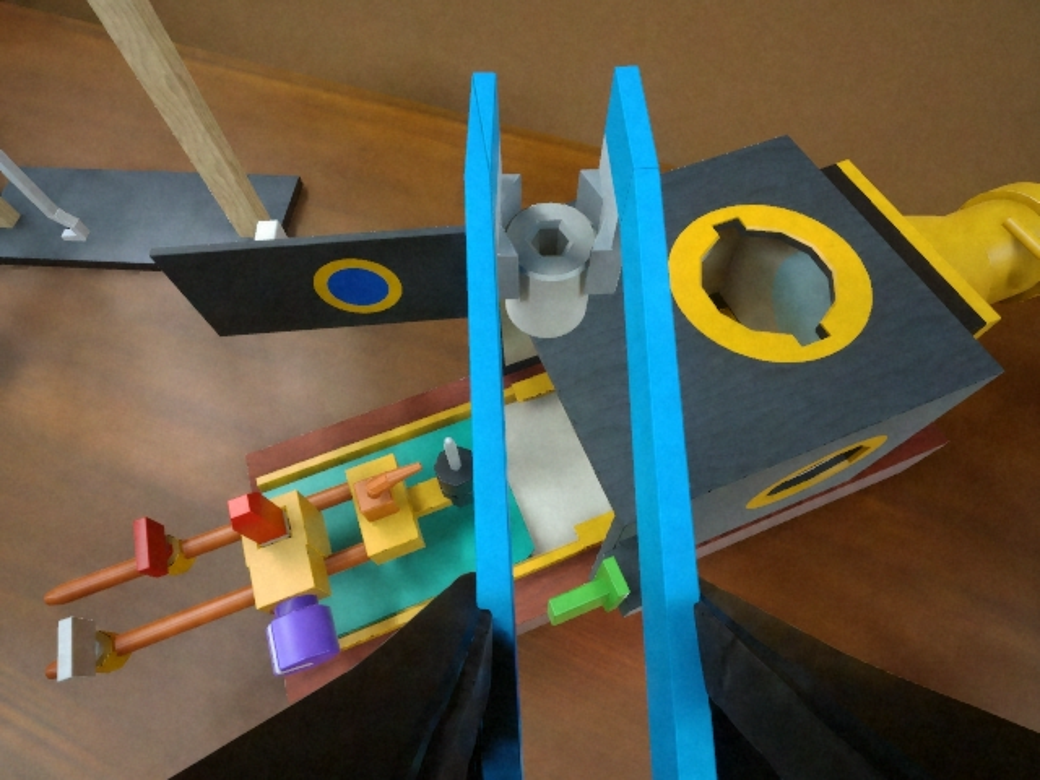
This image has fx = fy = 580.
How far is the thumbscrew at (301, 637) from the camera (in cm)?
23.0
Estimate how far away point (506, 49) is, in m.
0.465
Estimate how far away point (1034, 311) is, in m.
0.417
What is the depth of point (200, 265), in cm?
25.0
